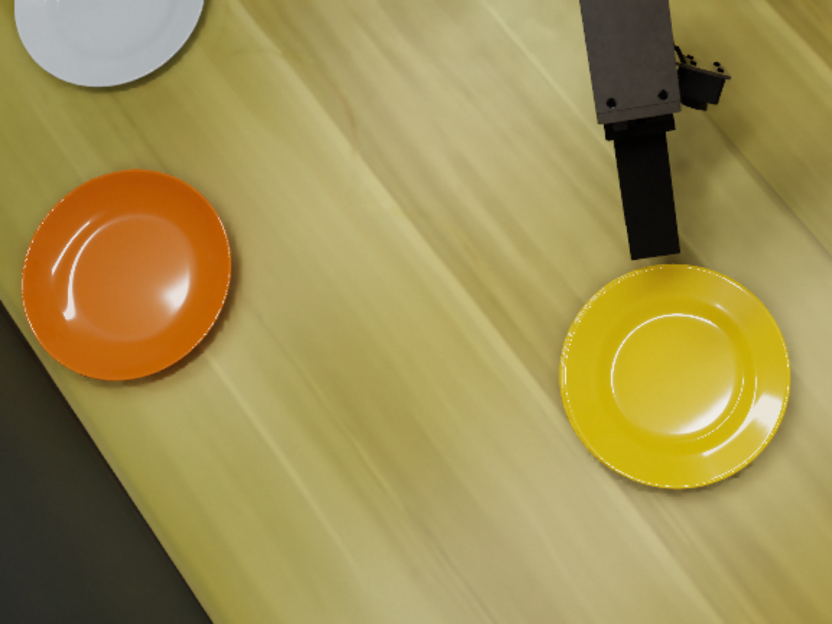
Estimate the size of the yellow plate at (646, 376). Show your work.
Actual size ≈ 14.5 cm
Edge pixels: (562, 377), (790, 377)
Size in pixels = 790 - 562 = 228 px
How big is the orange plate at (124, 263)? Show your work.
Actual size ≈ 14.9 cm
Edge pixels: (47, 353), (204, 196)
Size in pixels = sqrt((204 - 47)^2 + (353 - 196)^2) = 222 px
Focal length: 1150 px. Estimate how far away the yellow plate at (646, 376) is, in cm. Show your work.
Depth = focal length * actual size / size in pixels = 1150 * 14.5 / 228 = 73.1 cm
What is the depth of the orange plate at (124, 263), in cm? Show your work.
Depth = focal length * actual size / size in pixels = 1150 * 14.9 / 222 = 77.2 cm
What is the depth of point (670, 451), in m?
0.731
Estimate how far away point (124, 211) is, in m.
0.806
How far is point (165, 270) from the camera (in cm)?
79.4
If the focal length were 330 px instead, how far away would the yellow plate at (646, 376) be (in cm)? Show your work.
Depth = focal length * actual size / size in pixels = 330 * 14.5 / 228 = 21.0 cm
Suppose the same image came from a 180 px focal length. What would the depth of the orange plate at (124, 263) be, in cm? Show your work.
Depth = focal length * actual size / size in pixels = 180 * 14.9 / 222 = 12.1 cm
